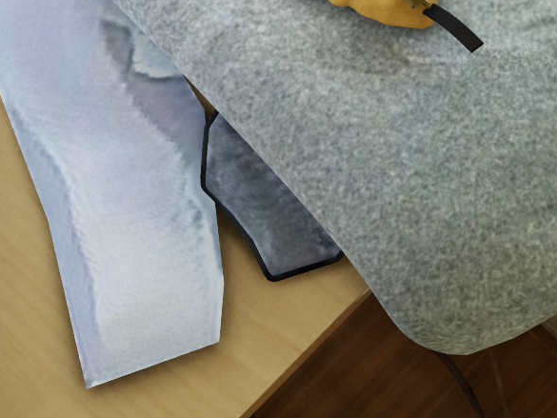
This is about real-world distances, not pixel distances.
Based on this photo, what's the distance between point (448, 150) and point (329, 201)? 7.4 cm
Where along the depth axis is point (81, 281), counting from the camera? 120.4 cm
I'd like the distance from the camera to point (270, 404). 195.1 cm
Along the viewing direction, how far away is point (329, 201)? 117.3 cm
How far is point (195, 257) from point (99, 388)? 9.5 cm
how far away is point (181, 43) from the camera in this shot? 119.3 cm
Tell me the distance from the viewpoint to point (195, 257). 120.4 cm
